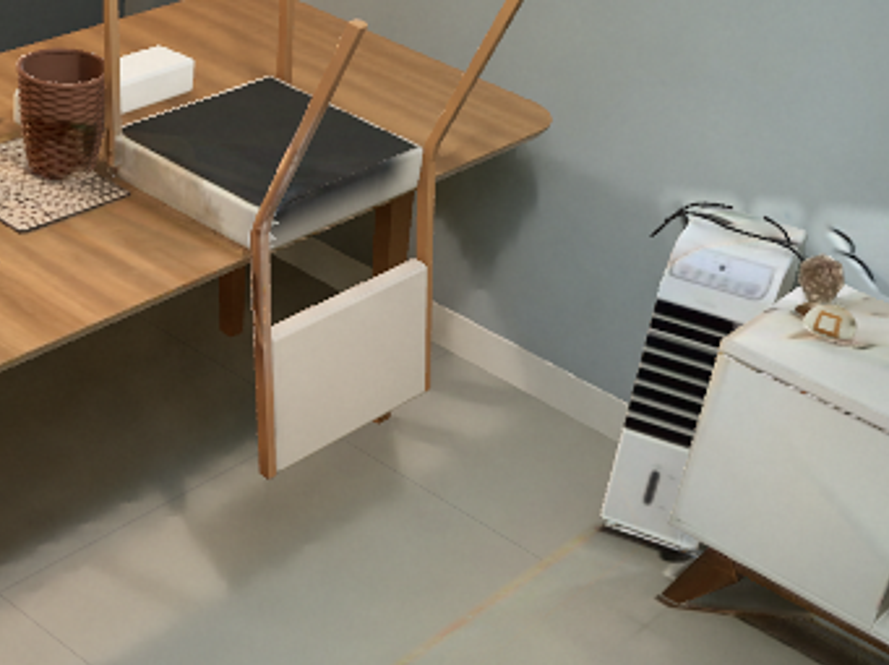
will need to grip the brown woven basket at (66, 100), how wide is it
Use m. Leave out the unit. 0.14
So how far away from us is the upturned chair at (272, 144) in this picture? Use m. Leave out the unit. 3.01
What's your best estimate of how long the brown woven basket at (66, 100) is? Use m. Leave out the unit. 0.24
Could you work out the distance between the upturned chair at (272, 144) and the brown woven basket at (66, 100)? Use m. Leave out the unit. 0.37
